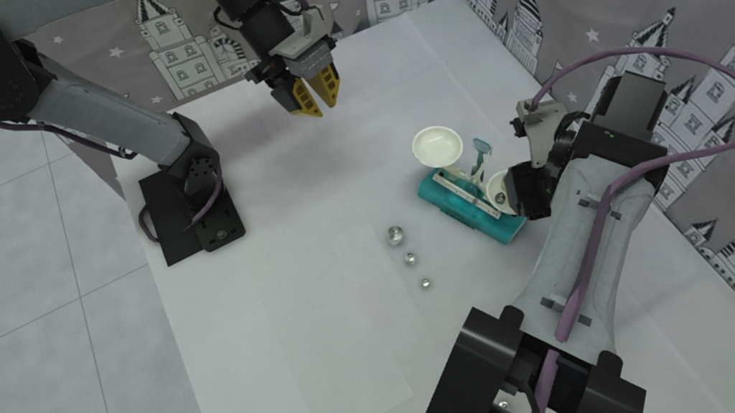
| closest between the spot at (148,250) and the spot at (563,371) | spot at (563,371) |
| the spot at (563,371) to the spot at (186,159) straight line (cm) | 57.2 |
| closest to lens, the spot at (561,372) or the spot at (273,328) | spot at (561,372) |
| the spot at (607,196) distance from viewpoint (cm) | 32.2 |
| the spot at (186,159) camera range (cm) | 68.3 |
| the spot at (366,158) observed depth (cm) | 81.9 |
